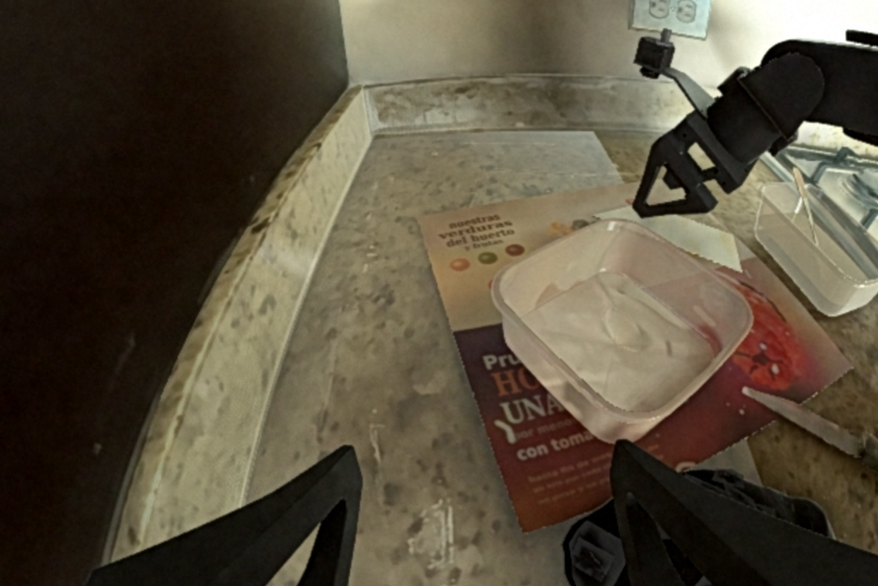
you're the gripper. is the point at (672, 461) less than 7 cm from your fingertips? Return JSON.
Answer: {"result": false}
I want to touch the point at (47, 212). How should I move, in my own frame? (in cm) A rough figure will do. Return JSON. Count right and up and forward as positive.
Answer: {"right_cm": -17, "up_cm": 7, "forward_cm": 2}
Would the gripper still be short of the point at (784, 496) after advancing 2 cm in the direction it points? Return JSON.
Answer: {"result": true}
Lateral shift needed to align the end effector with the point at (784, 496)? (in cm) A rough figure will do. Return JSON. Use signs: + is right.
Answer: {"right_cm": 17}
Please tell me if, in the camera image, the end effector must shift up or down to be aimed at the point at (784, 496). Return JSON.
Answer: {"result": "down"}
